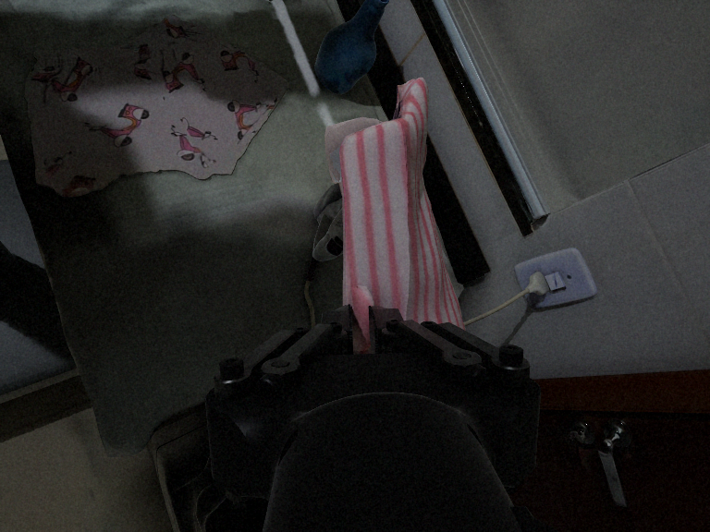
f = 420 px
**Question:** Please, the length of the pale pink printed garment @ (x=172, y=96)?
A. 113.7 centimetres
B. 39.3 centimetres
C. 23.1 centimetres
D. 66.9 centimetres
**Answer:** B

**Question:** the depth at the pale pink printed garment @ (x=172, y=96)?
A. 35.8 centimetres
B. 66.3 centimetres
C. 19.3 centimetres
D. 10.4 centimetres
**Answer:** B

